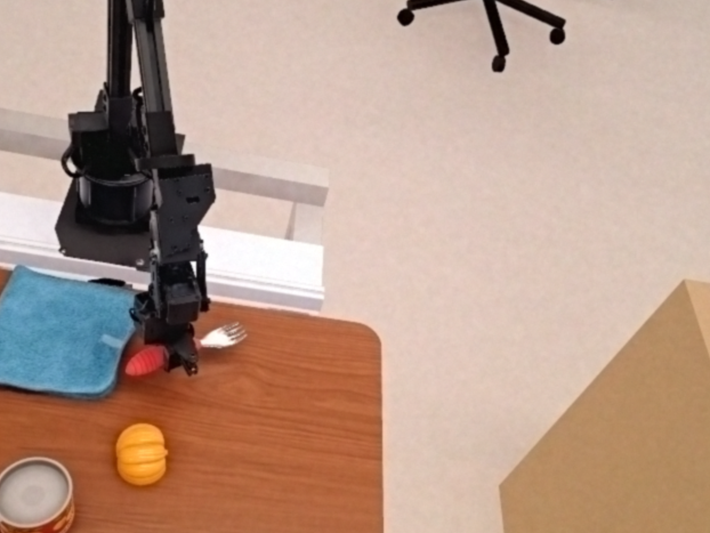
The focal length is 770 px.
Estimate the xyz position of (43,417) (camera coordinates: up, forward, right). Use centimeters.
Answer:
(-15.1, 76.4, -31.2)

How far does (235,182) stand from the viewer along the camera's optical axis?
3.513ft

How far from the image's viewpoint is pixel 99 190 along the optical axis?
34.23 inches

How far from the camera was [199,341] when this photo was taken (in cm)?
81.0

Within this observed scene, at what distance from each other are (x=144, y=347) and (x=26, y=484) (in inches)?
8.15

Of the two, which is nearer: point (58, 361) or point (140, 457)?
point (140, 457)

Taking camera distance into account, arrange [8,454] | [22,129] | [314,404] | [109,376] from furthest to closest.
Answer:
1. [22,129]
2. [314,404]
3. [109,376]
4. [8,454]

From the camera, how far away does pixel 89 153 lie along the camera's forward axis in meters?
0.845

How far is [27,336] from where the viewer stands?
804 mm

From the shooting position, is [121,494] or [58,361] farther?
[58,361]

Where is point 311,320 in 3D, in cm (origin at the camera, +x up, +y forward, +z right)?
(-6.4, 91.8, -5.3)

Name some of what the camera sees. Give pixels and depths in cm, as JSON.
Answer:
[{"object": "blue folded cloth", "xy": [77, 345], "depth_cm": 81.0}, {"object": "red handled fork", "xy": [145, 364], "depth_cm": 77.4}, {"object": "orange pumpkin", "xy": [143, 461], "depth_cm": 73.3}]

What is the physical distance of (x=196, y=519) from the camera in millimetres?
735

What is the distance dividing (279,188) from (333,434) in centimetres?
39.2

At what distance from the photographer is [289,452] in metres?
0.802

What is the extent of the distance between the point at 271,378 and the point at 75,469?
0.733 ft

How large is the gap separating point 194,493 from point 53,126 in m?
0.553

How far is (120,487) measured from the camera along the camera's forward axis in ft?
2.418
